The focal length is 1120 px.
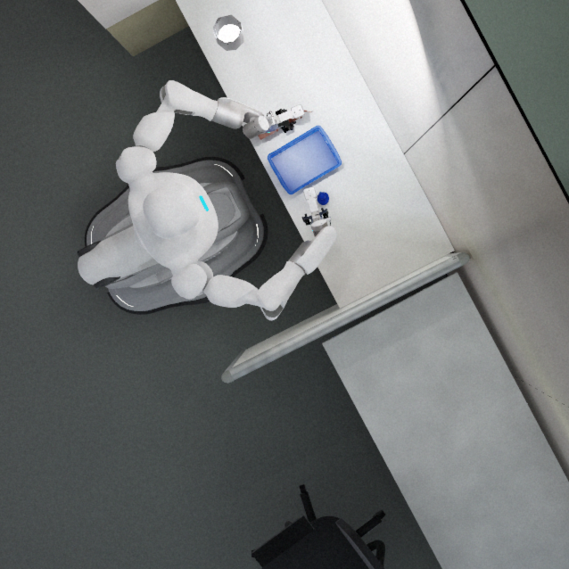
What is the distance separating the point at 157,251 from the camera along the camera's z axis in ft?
12.817

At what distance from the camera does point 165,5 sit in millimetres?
4570

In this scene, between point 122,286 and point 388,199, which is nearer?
point 388,199

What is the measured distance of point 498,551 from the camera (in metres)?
4.438

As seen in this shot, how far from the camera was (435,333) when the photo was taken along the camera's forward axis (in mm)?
4417

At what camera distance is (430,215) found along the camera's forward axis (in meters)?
4.403

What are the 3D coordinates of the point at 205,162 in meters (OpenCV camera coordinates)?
(-0.358, -0.553, 5.089)

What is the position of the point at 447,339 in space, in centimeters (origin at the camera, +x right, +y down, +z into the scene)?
(63.9, 21.5, 441.6)

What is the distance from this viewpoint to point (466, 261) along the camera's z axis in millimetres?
4046

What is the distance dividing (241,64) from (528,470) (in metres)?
1.951

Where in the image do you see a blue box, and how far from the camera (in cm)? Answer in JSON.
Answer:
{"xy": [313, 152], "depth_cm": 440.3}

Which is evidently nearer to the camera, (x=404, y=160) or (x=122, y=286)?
(x=404, y=160)

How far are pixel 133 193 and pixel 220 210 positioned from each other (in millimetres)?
988

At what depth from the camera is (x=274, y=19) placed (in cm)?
439.4

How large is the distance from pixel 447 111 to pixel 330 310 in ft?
5.394

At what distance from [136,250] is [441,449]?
4.676ft

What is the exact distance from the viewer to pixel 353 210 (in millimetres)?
4409
